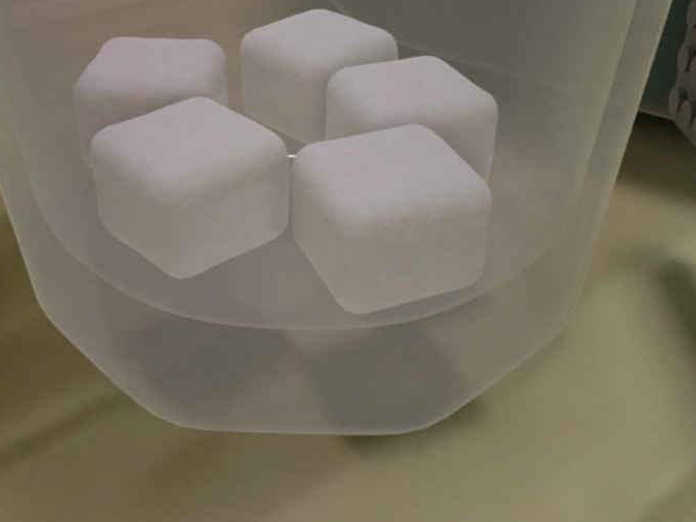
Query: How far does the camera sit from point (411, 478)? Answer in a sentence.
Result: The depth of point (411, 478) is 89 mm.
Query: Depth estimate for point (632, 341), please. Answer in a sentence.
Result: The camera depth at point (632, 341) is 106 mm.
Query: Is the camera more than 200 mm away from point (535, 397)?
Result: no
